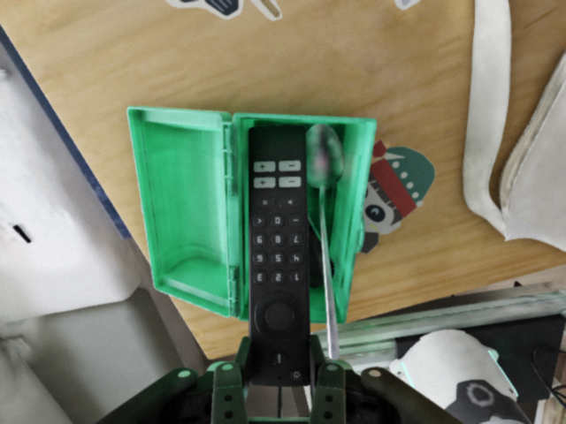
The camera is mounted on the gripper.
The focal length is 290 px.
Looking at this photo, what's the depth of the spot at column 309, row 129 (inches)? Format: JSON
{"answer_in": 8.0}
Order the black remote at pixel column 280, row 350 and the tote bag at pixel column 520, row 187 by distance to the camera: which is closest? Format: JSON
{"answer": "black remote"}
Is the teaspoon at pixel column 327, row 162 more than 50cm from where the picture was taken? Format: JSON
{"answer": false}
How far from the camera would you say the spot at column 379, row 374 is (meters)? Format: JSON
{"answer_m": 0.127}
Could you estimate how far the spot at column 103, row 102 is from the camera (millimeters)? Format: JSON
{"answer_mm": 205}
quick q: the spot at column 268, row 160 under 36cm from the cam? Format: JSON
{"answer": true}
